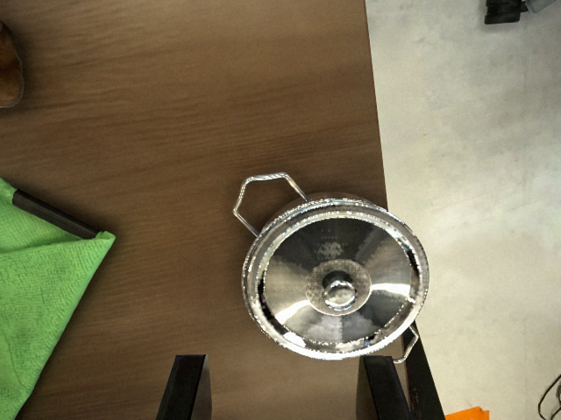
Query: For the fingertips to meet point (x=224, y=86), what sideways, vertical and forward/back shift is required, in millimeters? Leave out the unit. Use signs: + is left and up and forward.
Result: 30, 55, 144
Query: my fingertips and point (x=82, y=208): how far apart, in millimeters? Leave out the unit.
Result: 182
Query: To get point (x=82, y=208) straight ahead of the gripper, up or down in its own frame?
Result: down
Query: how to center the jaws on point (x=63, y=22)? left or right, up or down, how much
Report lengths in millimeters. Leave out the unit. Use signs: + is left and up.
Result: 107, 85
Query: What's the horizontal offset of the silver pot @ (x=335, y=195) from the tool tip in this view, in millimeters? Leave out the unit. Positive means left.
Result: -29
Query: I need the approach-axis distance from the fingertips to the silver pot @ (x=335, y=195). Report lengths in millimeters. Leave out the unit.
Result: 131
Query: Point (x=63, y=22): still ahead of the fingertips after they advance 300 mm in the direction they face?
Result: nope
